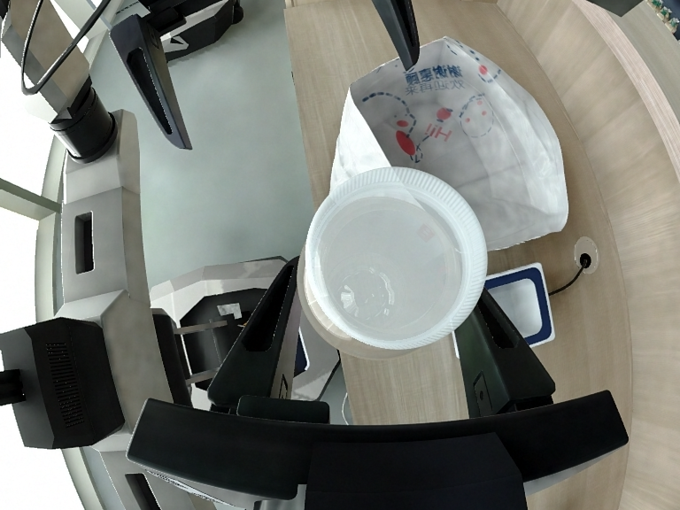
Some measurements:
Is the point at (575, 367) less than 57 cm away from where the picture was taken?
Yep.
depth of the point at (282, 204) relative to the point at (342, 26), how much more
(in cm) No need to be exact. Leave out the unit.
72
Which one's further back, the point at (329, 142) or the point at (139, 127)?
point at (139, 127)
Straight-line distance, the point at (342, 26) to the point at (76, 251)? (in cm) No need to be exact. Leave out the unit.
59
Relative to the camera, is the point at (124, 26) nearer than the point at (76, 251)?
Yep.
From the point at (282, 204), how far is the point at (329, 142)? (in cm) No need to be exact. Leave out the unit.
80
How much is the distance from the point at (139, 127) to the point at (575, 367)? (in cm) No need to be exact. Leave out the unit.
193
